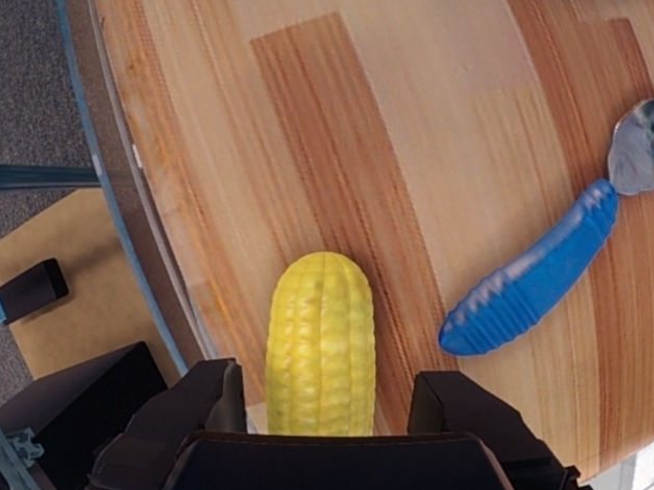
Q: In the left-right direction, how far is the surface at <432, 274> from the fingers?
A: I'd say 3.2 centimeters right.
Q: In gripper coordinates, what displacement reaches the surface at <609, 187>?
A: Move the gripper 9.2 centimeters right, 6.3 centimeters up and 2.0 centimeters forward.
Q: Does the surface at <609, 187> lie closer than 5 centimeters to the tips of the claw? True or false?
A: False
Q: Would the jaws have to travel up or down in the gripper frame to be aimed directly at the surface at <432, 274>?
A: It's up in the gripper's frame.
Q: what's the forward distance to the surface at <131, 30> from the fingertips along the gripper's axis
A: 2.7 centimeters forward.
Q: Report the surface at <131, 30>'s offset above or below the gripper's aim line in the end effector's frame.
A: Shift 11.6 centimeters up.
